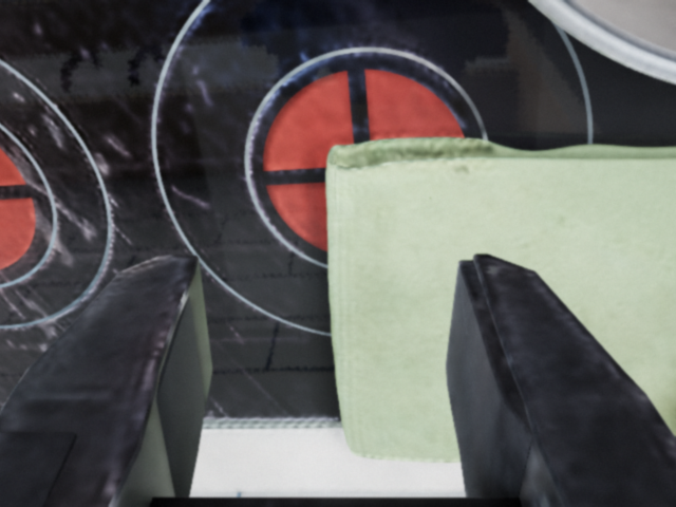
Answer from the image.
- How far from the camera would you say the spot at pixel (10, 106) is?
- ~15.7 centimeters
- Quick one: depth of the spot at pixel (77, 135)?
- ~16.0 centimeters
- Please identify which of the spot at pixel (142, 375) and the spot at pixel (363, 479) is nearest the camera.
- The spot at pixel (142, 375)
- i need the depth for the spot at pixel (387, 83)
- ~14.7 centimeters
